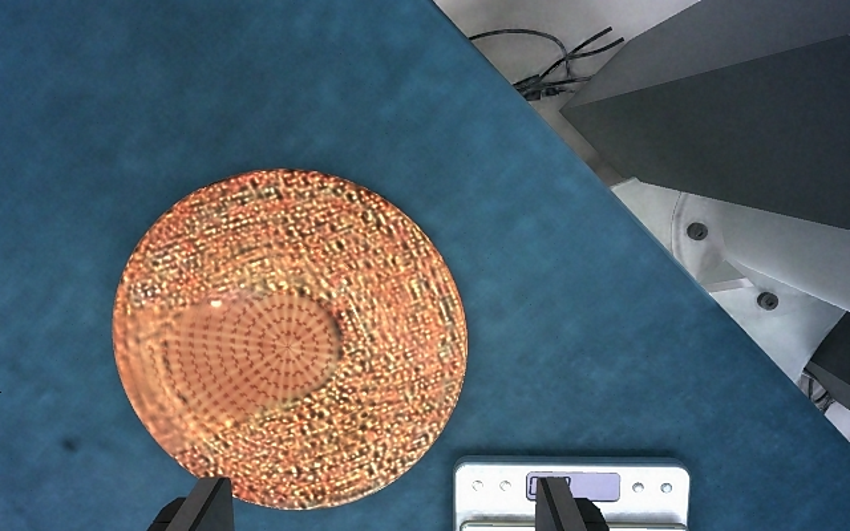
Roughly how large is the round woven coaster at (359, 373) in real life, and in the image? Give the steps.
Physical size ≈ 15.5 cm
Edges: (164, 212), (415, 463)
Apparent size = √((415 − 164)² + (463 − 212)²) = 355 px
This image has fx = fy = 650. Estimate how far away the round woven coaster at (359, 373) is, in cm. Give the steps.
Depth = focal length × physical size / apparent size = 650 × 15.5 / 355 = 28.4 cm
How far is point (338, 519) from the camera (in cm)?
30.6
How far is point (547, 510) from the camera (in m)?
0.15
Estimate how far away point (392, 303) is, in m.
0.28
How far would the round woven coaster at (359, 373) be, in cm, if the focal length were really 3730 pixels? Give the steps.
Depth = focal length × physical size / apparent size = 3730 × 15.5 / 355 = 162.9 cm
